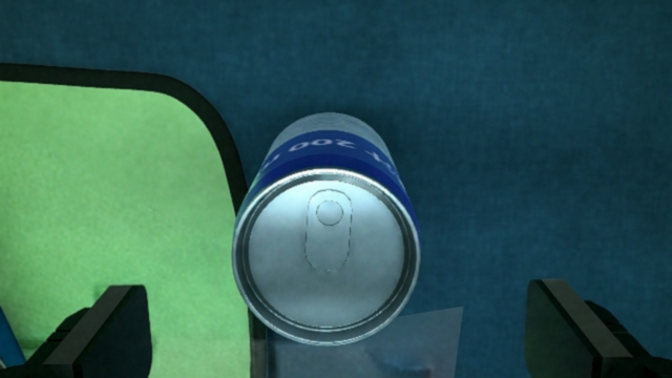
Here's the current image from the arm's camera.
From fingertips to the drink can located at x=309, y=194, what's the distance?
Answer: ~3.5 cm
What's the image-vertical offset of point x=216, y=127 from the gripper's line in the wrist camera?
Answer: 2.3 cm up
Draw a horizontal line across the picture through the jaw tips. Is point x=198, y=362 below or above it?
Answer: below
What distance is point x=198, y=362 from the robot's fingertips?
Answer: ~16.4 cm
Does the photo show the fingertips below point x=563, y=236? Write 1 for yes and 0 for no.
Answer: 1
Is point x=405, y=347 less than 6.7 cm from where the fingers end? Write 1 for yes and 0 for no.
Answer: 0
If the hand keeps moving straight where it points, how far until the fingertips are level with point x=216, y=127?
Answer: ~12.5 cm
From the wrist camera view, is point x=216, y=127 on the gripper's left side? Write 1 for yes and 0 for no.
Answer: 1
